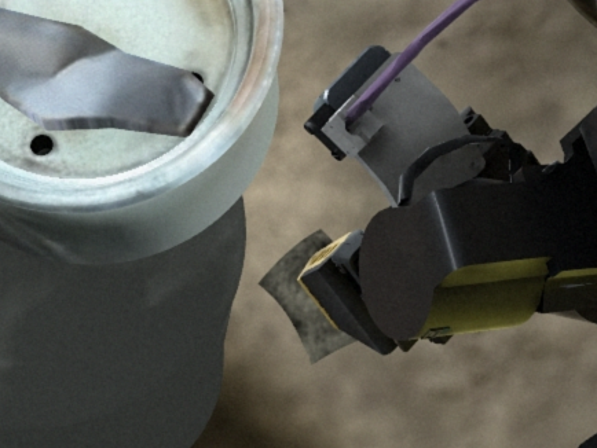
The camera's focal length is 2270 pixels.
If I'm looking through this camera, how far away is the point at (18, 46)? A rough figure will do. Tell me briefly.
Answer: 46 inches.
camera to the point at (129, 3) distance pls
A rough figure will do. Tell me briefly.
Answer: Close to 46 inches.
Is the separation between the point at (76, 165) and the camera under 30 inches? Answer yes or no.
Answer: no
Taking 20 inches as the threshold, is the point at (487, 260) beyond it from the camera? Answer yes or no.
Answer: yes
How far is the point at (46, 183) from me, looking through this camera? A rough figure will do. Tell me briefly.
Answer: I'd estimate 44 inches.
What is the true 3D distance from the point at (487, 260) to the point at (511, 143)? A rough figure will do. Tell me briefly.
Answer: It's about 4 inches.
